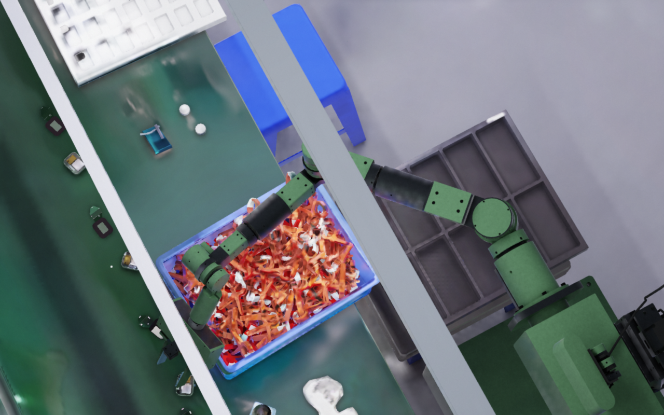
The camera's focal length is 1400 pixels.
The white cloth near (327, 393) is more remote from the camera than the surface at (384, 237) by 1.12 metres.
The range offset of the surface at (203, 128) beyond the surface at (26, 25) is 0.45 metres.
The surface at (138, 23) has a depth from the camera of 3.40 metres.
Relative to the camera, the surface at (545, 293) sits at a depth of 2.83 metres.
The camera's distance to the surface at (302, 299) comes out to 3.15 metres.
The surface at (243, 15) sits 2.15 metres from the camera.
